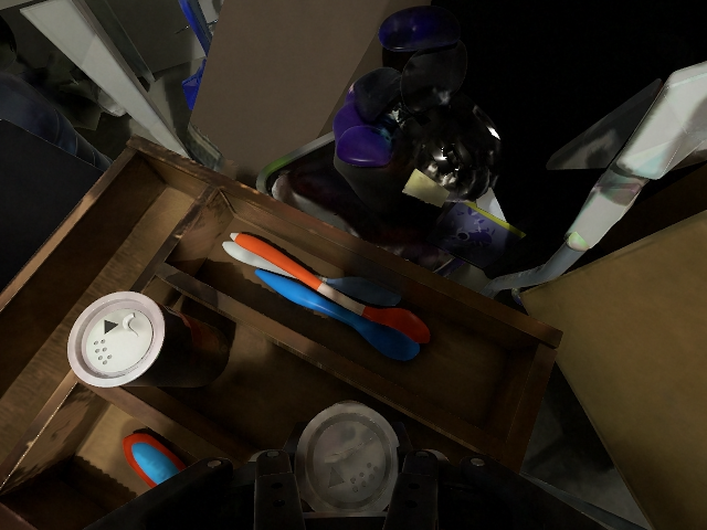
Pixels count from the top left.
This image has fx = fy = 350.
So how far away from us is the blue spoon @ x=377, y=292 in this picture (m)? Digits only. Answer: 0.251
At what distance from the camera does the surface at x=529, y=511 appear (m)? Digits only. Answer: 0.096
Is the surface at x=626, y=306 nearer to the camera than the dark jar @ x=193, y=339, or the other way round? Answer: dark jar @ x=193, y=339
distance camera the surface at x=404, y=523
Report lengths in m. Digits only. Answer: 0.083
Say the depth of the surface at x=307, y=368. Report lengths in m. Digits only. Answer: 0.235
